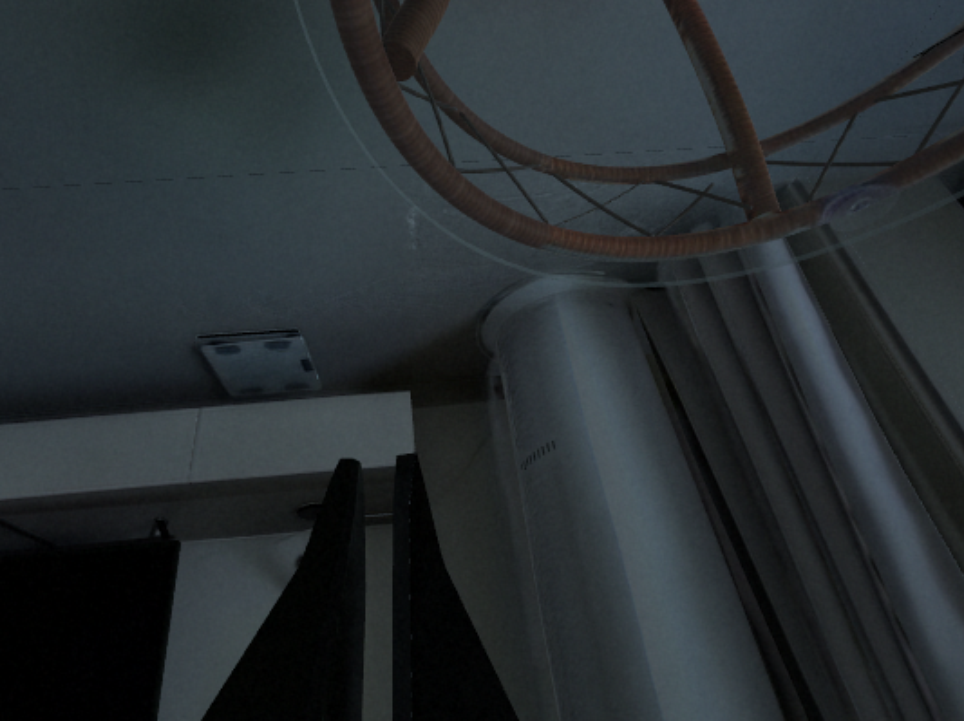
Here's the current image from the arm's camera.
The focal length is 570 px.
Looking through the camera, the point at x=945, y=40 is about thirty-one centimetres away.
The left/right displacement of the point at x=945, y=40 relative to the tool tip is thirty centimetres right.
